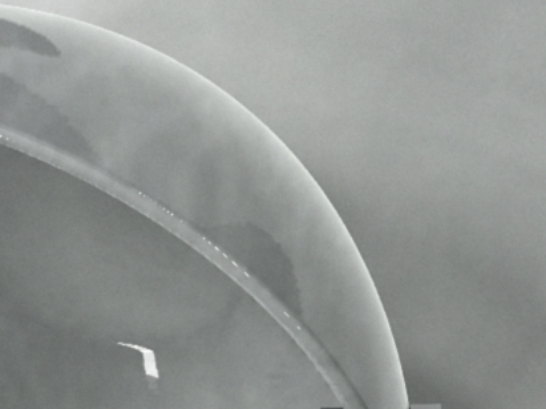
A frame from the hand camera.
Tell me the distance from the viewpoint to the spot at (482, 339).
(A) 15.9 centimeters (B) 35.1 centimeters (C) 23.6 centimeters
(C) 23.6 centimeters
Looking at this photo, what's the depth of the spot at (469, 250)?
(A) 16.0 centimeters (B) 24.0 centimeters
(B) 24.0 centimeters
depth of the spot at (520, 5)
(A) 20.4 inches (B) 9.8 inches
(B) 9.8 inches
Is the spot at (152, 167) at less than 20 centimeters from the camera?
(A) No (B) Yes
(B) Yes
